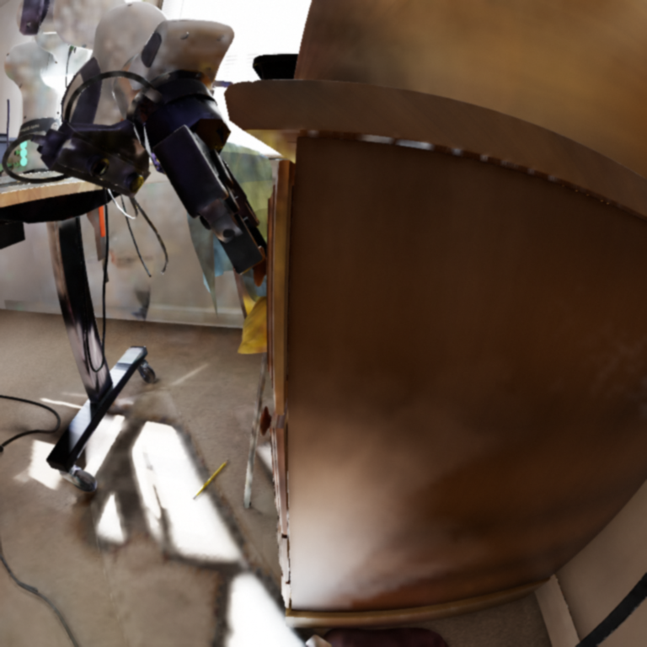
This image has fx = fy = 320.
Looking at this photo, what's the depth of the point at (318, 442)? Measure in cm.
approx. 21.2 cm
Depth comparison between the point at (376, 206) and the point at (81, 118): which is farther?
the point at (81, 118)
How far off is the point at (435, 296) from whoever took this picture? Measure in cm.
approx. 16.6 cm
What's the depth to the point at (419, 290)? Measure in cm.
approx. 16.5 cm
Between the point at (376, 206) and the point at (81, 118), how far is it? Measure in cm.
approx. 32.0 cm
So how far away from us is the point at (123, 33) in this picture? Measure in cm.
approx. 16.6 cm
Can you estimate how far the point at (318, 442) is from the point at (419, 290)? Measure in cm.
approx. 12.4 cm
